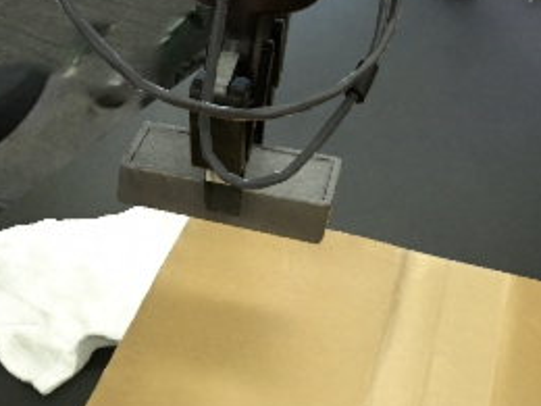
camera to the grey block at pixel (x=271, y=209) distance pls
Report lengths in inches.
22.1 in

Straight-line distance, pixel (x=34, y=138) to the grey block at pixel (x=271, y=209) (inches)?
79.7 in

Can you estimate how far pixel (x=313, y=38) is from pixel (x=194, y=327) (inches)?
37.4 in

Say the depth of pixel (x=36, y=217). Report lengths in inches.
42.8 in

